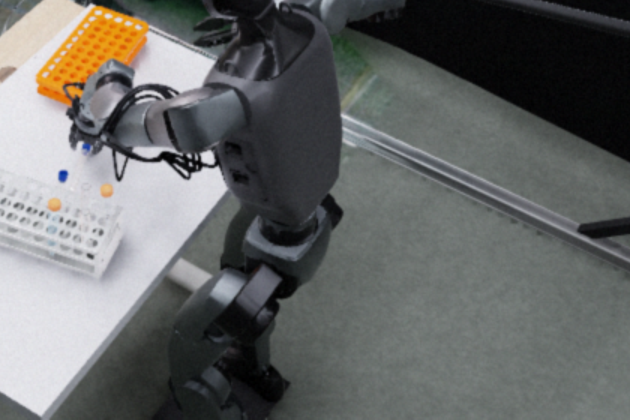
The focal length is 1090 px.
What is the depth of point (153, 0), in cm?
331.2
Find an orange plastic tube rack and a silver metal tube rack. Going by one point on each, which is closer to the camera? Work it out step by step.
Orange plastic tube rack: pixel (116, 36), depth ≈ 214.3 cm
Silver metal tube rack: pixel (27, 222), depth ≈ 181.5 cm
Comparison: 181.5 < 214.3
Closer to the camera: silver metal tube rack
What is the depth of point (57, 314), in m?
1.706
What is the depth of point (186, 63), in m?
2.124
